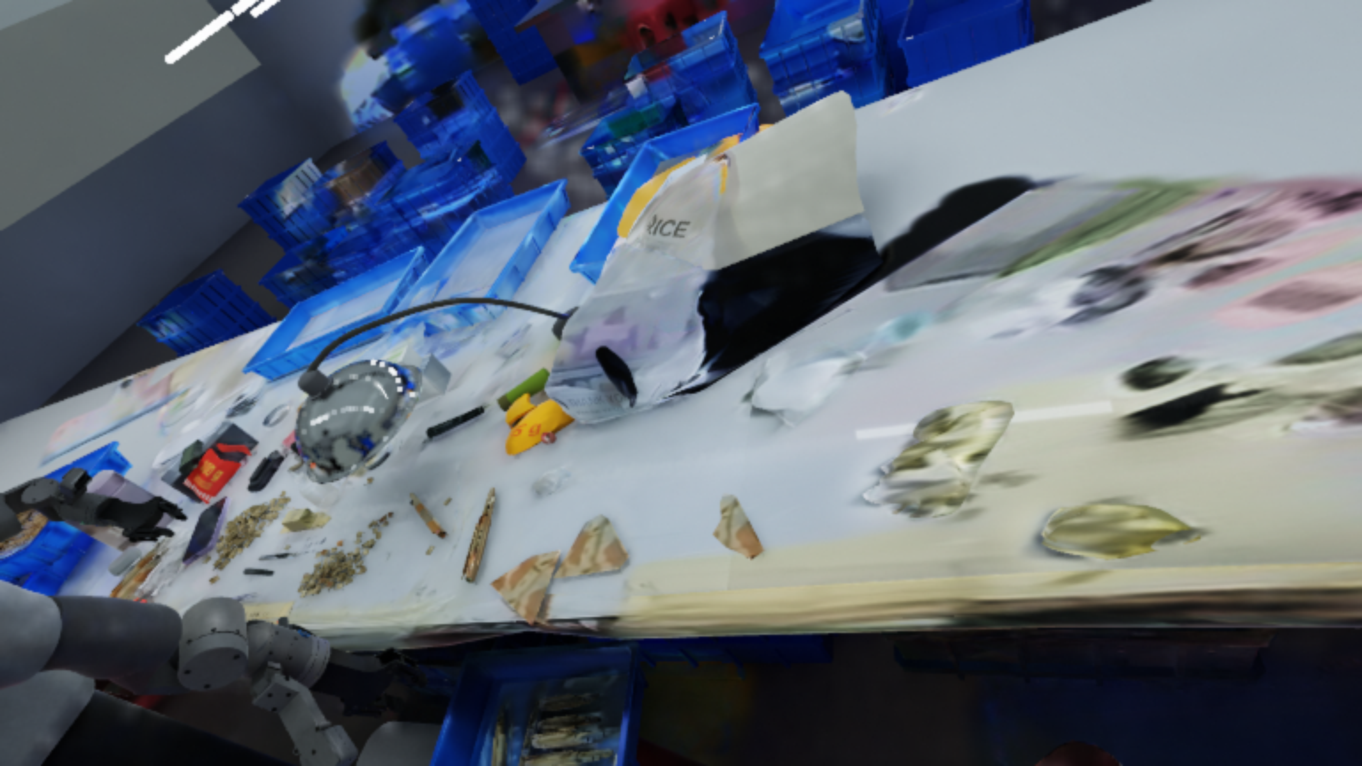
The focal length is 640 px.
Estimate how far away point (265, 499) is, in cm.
141.9
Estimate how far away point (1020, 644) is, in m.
1.103
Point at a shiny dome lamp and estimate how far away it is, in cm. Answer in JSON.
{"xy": [360, 424], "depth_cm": 101.8}
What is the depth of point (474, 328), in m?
1.541
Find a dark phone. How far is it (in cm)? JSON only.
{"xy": [203, 547], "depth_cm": 136.6}
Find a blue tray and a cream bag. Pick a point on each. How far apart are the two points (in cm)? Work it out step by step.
Blue tray: at (477, 270), depth ≈ 175.5 cm
Cream bag: at (793, 201), depth ≈ 102.6 cm
Offset in the image plane ≈ 73.8 cm
Depth offset = 175.5 − 102.6 = 72.9 cm
Distance = √(offset in the image plane² + depth offset²) = √(73.8² + 72.9²) = 103.7 cm
